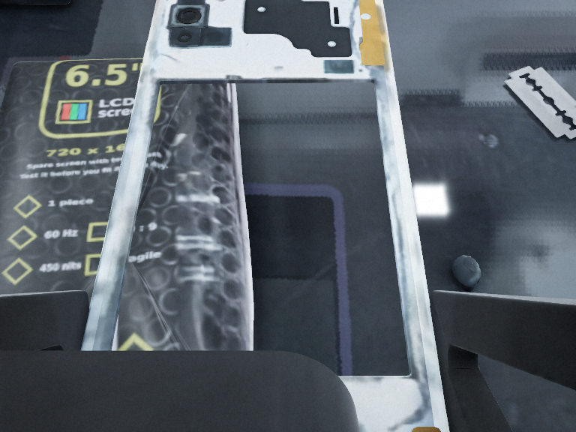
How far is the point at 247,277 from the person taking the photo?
0.176m

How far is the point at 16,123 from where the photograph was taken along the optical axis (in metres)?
0.197

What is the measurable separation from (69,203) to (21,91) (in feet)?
0.188

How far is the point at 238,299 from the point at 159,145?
64mm

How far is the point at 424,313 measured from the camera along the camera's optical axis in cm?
11.5

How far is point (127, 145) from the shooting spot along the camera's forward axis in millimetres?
142

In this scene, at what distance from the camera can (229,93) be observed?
0.220 metres

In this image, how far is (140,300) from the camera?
0.526 ft

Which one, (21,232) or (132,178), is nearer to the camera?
(132,178)

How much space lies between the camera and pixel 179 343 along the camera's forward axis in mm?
153

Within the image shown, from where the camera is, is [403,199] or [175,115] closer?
[403,199]

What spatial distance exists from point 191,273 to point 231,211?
0.105 feet

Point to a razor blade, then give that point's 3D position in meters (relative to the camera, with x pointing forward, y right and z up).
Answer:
(526, 90), at (0.246, 0.109, 0.057)

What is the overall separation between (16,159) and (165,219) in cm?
5.9

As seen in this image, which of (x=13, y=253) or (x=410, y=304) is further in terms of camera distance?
(x=13, y=253)

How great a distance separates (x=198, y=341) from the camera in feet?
0.504

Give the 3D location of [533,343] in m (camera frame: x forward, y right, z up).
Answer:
(0.071, 0.033, -0.017)

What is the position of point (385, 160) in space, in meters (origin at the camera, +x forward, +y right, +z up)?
(0.138, 0.025, 0.014)
